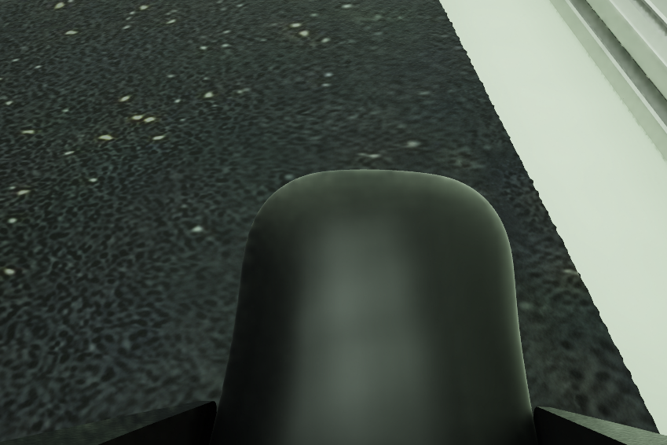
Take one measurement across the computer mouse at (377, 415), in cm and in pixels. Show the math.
Real span ≈ 5.9 cm
Opposite edges: (216, 415), (532, 415)
Span in pixels = 532 − 216 = 316 px
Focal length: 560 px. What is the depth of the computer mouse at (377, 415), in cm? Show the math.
Distance from the camera = focal length × real span ÷ span in pixels = 560 × 5.9 ÷ 316 = 10.5 cm
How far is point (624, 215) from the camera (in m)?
0.292
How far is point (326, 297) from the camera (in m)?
0.105
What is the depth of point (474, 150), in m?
0.296
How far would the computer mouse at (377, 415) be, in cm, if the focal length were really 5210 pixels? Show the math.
Distance from the camera = focal length × real span ÷ span in pixels = 5210 × 5.9 ÷ 316 = 97.3 cm
